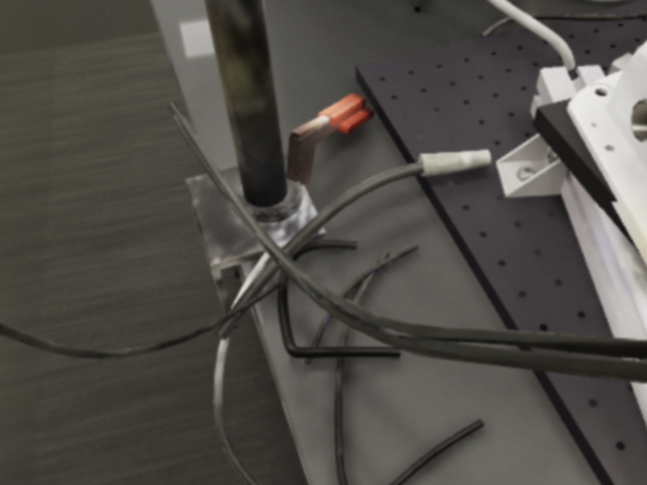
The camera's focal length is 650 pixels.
- Depth reading at the spot at pixel (319, 50)?
- about 578 mm
- does the camera sit more than 900 mm from the spot at pixel (220, 313)
- yes
- Depth estimate for the spot at pixel (615, 350), please.
- about 144 mm
- I'd like the distance from the camera to the spot at pixel (254, 432).
- about 1192 mm
- Find the depth of the spot at pixel (286, 480).
- about 1130 mm
